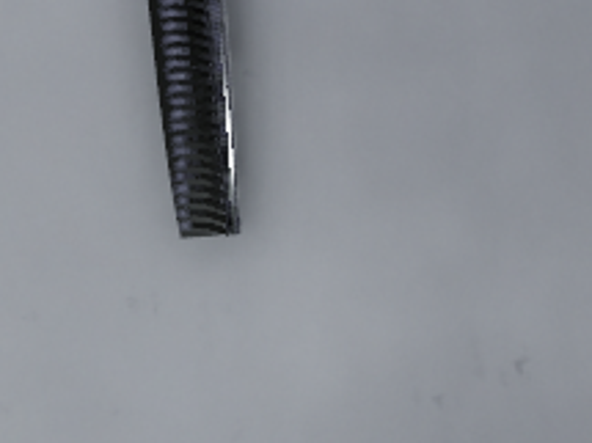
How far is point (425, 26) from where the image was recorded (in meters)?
0.31

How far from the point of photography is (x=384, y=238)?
0.32 m

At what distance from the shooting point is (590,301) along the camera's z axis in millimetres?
311

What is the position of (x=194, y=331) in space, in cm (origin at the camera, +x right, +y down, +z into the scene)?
(-1.7, 1.8, 32.3)

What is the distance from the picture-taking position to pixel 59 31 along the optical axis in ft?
1.06

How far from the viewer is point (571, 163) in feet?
1.01

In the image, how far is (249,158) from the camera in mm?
319

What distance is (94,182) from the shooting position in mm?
324

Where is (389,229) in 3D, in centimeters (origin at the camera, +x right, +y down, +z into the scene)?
(1.5, 0.1, 31.6)

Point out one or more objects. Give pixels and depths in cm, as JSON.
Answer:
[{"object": "silver thinning scissors", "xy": [194, 152], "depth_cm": 31.6}]

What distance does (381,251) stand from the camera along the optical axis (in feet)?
1.04
